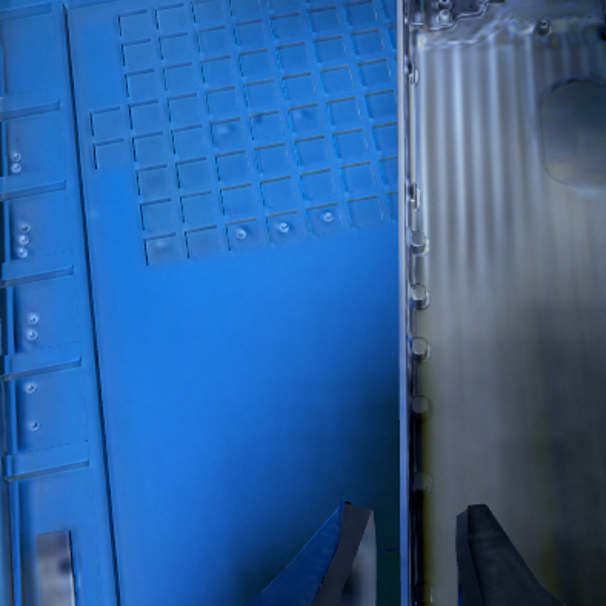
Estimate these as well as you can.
With 0.03 metres more along my pointing direction, would I still be short of the spot at <459, 203>? Yes or no? Answer: Yes.
What forward distance along the gripper's axis separates the fingertips from the spot at <271, 268>, in m? Answer: 0.056 metres in the pointing direction.
lateral delta fingertips to the spot at <271, 268>
Answer in m. Answer: It's 0.026 metres to the left.
How big is the sideways gap from the hand to the spot at <459, 203>, and which way, in m? Answer: It comes to 0.009 metres to the right.
